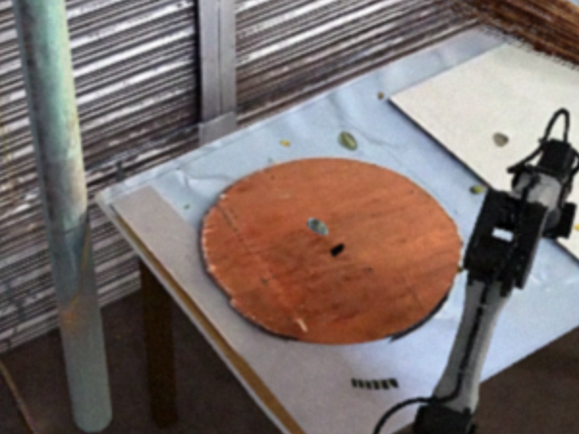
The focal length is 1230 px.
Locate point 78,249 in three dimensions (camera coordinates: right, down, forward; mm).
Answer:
(-421, 65, 2448)

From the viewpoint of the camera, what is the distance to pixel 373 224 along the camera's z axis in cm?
234.3

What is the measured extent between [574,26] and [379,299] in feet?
2.815

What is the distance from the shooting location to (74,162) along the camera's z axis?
229.8 cm

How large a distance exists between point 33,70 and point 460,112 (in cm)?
92.5

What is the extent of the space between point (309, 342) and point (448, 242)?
35.8 centimetres

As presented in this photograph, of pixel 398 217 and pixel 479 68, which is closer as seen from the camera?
pixel 398 217

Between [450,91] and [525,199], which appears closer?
[525,199]

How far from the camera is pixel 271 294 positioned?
221.1 cm

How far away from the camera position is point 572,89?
2646 millimetres

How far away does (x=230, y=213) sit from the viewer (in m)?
2.356

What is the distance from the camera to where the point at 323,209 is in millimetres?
2369

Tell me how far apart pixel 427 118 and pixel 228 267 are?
0.585 metres

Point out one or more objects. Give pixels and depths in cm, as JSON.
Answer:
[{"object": "round copper-orange disk", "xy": [244, 244], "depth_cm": 229.8}]

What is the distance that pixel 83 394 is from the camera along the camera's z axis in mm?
2762

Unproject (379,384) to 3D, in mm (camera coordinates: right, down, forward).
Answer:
(149, 279, 2080)

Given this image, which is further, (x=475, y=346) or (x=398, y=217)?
(x=398, y=217)

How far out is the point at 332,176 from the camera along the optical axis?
7.994 feet
